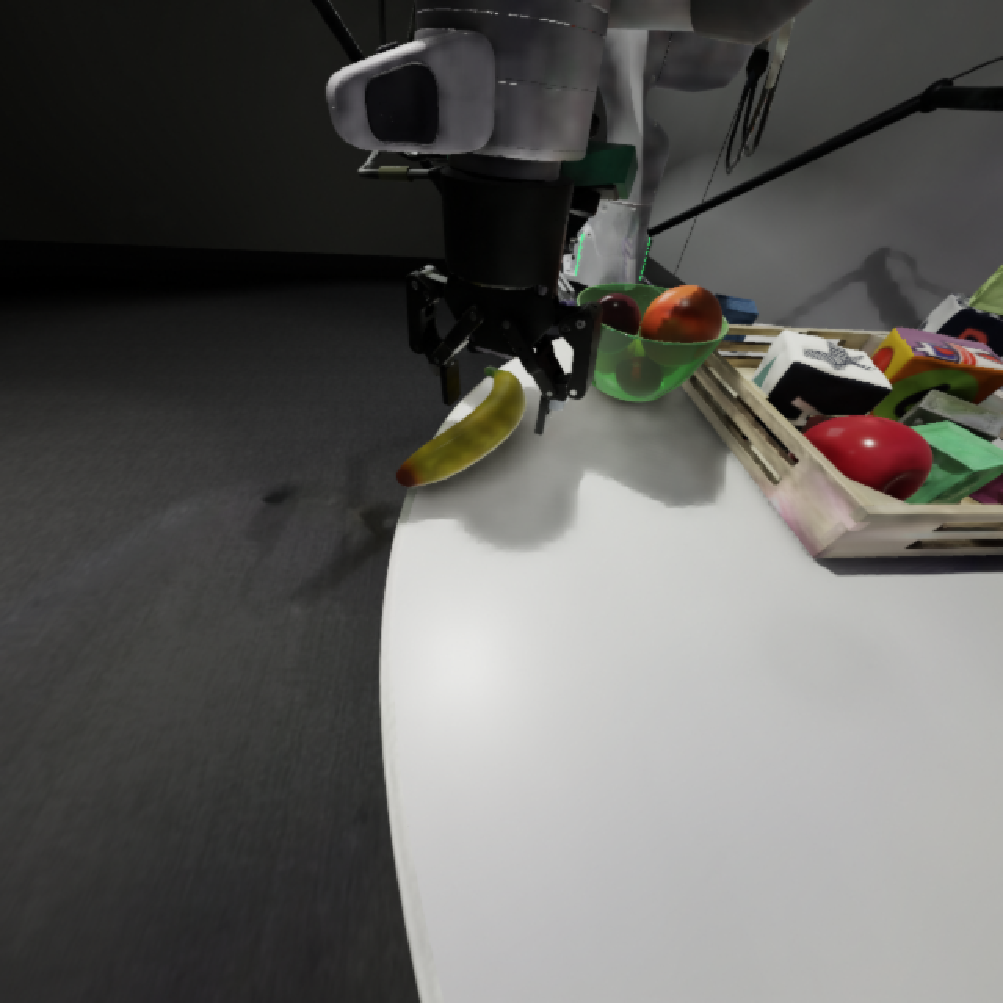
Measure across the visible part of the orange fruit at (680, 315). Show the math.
Real span ~ 5.1 cm
Endpoints: (680, 287), (680, 343)
Span in pixels = 343 - 287 = 56 px
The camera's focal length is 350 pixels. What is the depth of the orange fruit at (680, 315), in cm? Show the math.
Distance from the camera = focal length * real span / span in pixels = 350 * 5.1 / 56 = 31.9 cm
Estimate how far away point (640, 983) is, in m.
0.129
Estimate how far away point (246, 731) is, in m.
1.036
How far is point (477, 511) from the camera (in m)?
0.275
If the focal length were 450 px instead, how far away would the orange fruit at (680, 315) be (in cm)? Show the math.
Distance from the camera = focal length * real span / span in pixels = 450 * 5.1 / 56 = 41.0 cm
